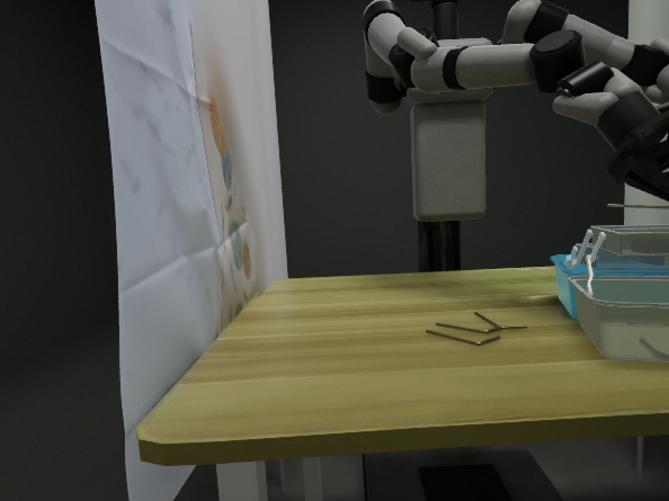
Query: Of pixel (494, 313) and pixel (482, 97), which sits deeper in the scene?
Options: pixel (494, 313) | pixel (482, 97)
Result: pixel (482, 97)
Query: Distance between pixel (653, 390) and pixel (421, 100) please
Options: 81 cm | 41 cm
Result: 81 cm
Query: Along the viewing direction, how far away is pixel (231, 373)?
Options: 47 cm | 27 cm | 15 cm
Result: 47 cm
